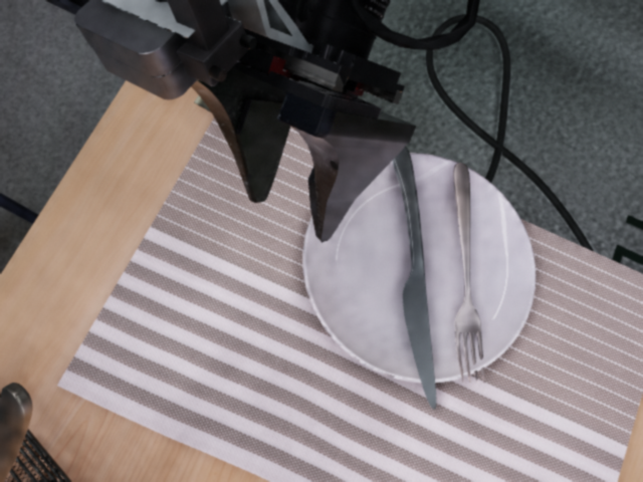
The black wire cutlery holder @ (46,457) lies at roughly 42.2 cm from the camera.
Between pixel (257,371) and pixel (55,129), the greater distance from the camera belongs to pixel (55,129).
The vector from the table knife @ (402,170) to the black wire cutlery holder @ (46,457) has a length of 36.3 cm.
